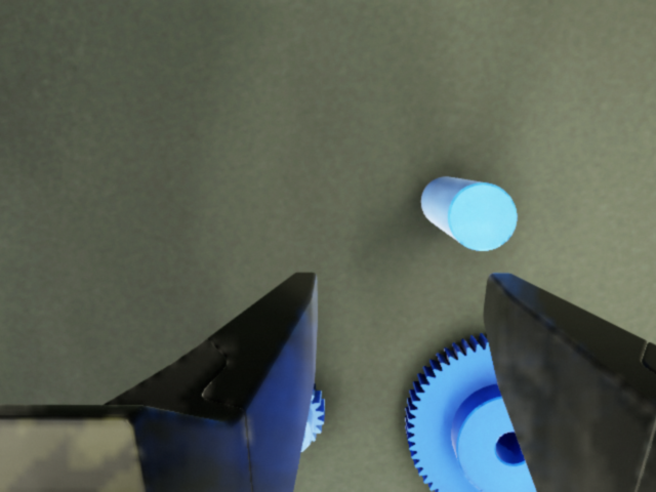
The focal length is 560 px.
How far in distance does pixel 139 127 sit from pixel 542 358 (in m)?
0.146

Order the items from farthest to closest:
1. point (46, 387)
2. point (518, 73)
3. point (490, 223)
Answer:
1. point (46, 387)
2. point (518, 73)
3. point (490, 223)

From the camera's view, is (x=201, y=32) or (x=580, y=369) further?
(x=201, y=32)

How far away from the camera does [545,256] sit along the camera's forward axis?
0.183 meters

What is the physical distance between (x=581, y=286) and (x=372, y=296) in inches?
2.72

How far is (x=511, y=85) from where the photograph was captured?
0.575 feet

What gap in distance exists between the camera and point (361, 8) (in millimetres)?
174

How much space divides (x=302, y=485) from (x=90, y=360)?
86 mm

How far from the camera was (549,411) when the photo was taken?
80 millimetres

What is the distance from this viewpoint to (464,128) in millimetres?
178

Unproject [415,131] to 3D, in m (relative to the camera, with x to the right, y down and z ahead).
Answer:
(0.028, -0.036, 0.178)

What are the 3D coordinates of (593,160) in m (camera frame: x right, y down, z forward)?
(0.085, -0.027, 0.178)

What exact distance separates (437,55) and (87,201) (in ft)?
0.401

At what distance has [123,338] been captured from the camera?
0.192 meters

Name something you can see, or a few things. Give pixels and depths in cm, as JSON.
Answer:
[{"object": "small blue cylinder", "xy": [490, 223], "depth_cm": 13.1}]

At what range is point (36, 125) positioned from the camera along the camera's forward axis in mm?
182

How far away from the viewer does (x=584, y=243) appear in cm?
18.2

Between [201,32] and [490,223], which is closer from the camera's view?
[490,223]
